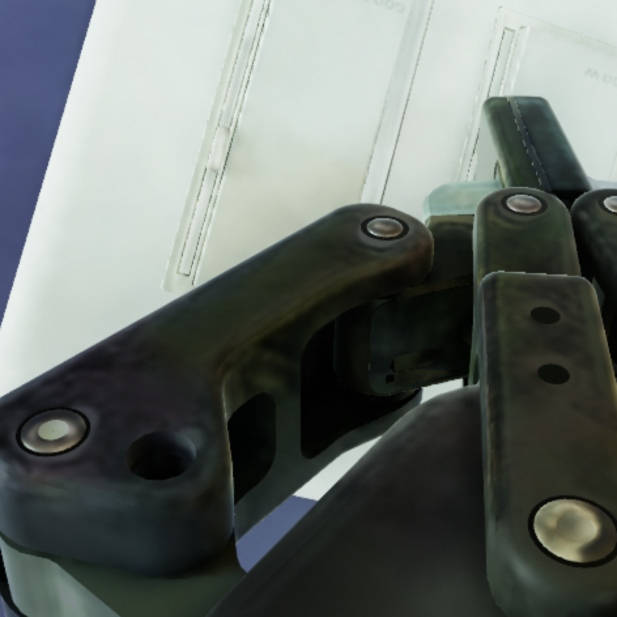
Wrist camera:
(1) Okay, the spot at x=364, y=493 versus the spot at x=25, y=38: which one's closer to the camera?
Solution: the spot at x=364, y=493
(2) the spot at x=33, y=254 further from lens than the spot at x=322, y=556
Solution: yep
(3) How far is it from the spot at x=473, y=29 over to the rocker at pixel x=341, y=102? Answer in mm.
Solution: ~30 millimetres
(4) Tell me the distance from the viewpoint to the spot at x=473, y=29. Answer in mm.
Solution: ~178 millimetres
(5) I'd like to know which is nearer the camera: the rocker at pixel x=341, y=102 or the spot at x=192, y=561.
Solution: the spot at x=192, y=561
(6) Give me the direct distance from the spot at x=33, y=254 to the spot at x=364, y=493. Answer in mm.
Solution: ~98 millimetres
